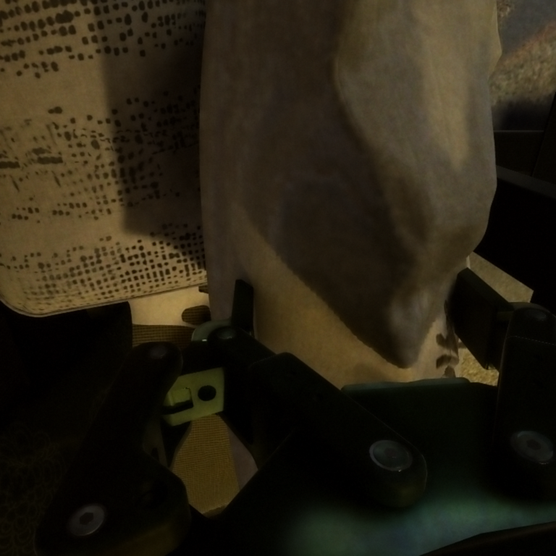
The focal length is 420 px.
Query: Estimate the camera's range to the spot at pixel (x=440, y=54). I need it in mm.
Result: Around 100 millimeters.
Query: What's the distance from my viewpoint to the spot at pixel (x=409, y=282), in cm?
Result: 10.7 centimeters, roughly.
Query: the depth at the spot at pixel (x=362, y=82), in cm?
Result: The depth is 8.8 centimeters.
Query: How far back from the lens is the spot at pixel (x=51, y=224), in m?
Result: 0.373 meters.
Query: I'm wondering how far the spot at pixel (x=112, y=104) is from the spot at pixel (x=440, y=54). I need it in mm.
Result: Just about 297 millimeters.
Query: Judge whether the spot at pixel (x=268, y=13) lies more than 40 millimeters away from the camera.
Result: Yes.
